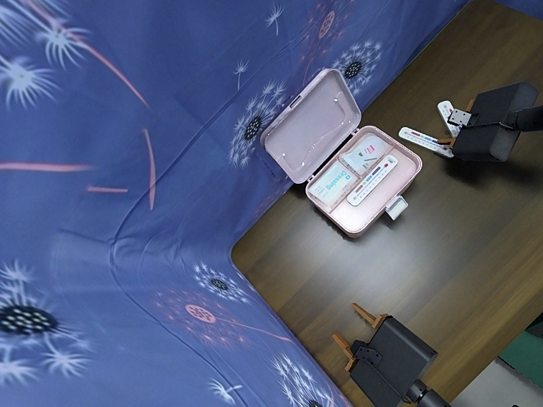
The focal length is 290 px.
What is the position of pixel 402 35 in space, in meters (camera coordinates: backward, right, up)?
(-0.684, 0.312, 0.399)

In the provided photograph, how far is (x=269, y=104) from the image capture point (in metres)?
0.561

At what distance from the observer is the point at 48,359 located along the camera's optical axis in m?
0.204

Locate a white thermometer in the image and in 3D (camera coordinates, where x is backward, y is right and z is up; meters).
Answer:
(432, 142), at (-0.737, 0.412, 0.157)

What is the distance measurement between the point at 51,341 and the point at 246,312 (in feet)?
1.083

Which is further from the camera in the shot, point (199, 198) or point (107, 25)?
point (199, 198)

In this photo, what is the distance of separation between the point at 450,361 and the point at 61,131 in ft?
2.625

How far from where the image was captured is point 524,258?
0.630m

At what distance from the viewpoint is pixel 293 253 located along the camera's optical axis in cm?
78.1

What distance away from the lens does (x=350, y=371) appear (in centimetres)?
55.4

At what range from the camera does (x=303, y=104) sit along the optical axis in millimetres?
613

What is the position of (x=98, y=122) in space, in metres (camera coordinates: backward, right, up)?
(-0.299, -0.180, 0.084)

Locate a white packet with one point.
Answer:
(363,162)

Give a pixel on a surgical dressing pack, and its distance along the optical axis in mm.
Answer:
(330, 193), 664 mm

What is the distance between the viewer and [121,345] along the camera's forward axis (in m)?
0.253

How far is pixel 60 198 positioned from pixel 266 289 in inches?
22.46

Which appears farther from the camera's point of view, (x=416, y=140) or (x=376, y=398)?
(x=416, y=140)

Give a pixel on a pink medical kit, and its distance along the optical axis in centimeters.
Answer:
(318, 104), 63.2 centimeters

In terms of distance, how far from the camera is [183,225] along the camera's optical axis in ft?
1.803

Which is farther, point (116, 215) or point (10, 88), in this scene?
point (116, 215)

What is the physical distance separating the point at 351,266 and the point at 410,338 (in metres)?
0.249
